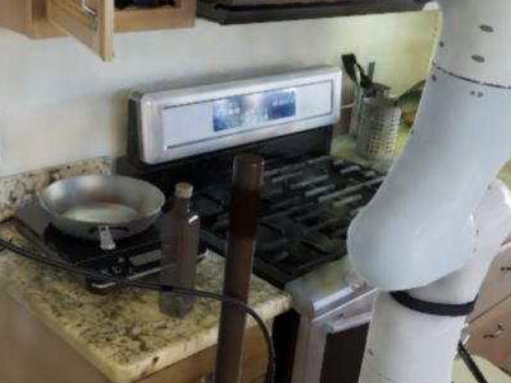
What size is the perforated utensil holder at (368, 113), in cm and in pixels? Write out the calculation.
Real size ≈ 21.7 cm
Edge pixels: (372, 160), (383, 97)
Size in pixels = sqrt((383 - 372)^2 + (160 - 97)^2) = 64 px
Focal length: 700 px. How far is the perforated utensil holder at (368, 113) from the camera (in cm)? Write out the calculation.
Distance from the camera = focal length * real size / size in pixels = 700 * 21.7 / 64 = 237.3 cm
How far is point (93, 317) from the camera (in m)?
1.303
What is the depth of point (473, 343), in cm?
231.3
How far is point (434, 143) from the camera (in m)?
0.752
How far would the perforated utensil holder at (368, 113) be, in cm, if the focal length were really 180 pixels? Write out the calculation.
Distance from the camera = focal length * real size / size in pixels = 180 * 21.7 / 64 = 61.0 cm
